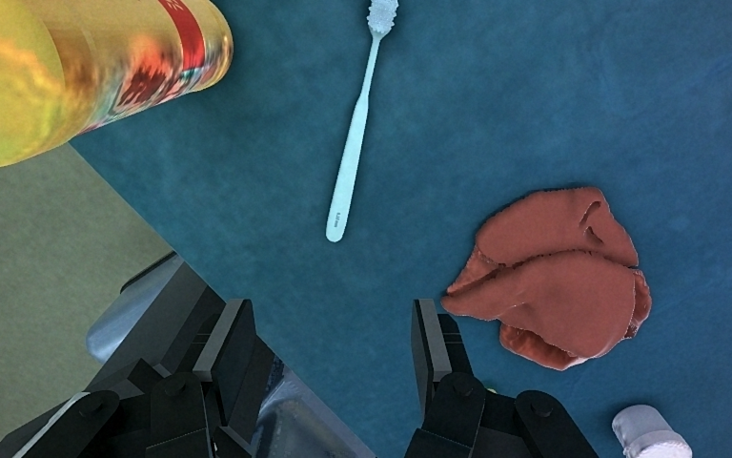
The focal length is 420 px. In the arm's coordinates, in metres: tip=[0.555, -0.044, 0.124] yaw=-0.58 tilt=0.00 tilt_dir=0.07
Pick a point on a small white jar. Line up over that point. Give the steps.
Small white jar: at (640, 422)
Where the gripper would land: (349, 168)
Gap right in the image ≈ 0.282 m
Gap up in the image ≈ -0.257 m
Image right, in the arm's axes = (cos(yaw), sin(yaw)) = (cos(-0.58), sin(-0.58)) = (0.836, -0.548)
Image up, in the arm's axes = (-sin(yaw), cos(yaw)) = (0.548, 0.836)
Move = gap right * image right + gap up * image up = 0.282 * (0.836, -0.548) + (-0.257) * (0.548, 0.836) = (0.095, -0.369) m
New position = tip + move = (0.555, -0.044) + (0.095, -0.369) = (0.650, -0.413) m
Distance to move = sqrt(0.095^2 + (-0.369)^2) = 0.381 m
Lined up before the move (within 0.02 m)? 0.381 >= 0.02, so no
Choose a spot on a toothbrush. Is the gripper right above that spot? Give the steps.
Toothbrush: at (334, 234)
Where the gripper would land: (349, 168)
Gap right in the image ≈ -0.015 m
Gap up in the image ≈ -0.056 m
Image right, in the arm's axes = (cos(yaw), sin(yaw)) = (cos(-0.58), sin(-0.58)) = (0.836, -0.548)
Image up, in the arm's axes = (-sin(yaw), cos(yaw)) = (0.548, 0.836)
Move = gap right * image right + gap up * image up = -0.015 * (0.836, -0.548) + (-0.056) * (0.548, 0.836) = (-0.043, -0.039) m
New position = tip + move = (0.555, -0.044) + (-0.043, -0.039) = (0.512, -0.083) m
Distance to move = sqrt((-0.043)^2 + (-0.039)^2) = 0.058 m
Lined up (within 0.02 m)? 0.058 >= 0.02, so no
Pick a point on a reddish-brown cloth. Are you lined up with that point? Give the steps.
Reddish-brown cloth: at (518, 254)
Where the gripper would land: (349, 168)
Gap right in the image ≈ 0.135 m
Gap up in the image ≈ -0.071 m
Image right, in the arm's axes = (cos(yaw), sin(yaw)) = (cos(-0.58), sin(-0.58)) = (0.836, -0.548)
Image up, in the arm's axes = (-sin(yaw), cos(yaw)) = (0.548, 0.836)
Move = gap right * image right + gap up * image up = 0.135 * (0.836, -0.548) + (-0.071) * (0.548, 0.836) = (0.074, -0.133) m
New position = tip + move = (0.555, -0.044) + (0.074, -0.133) = (0.629, -0.177) m
Distance to move = sqrt(0.074^2 + (-0.133)^2) = 0.152 m
Lined up (within 0.02 m)? 0.152 >= 0.02, so no
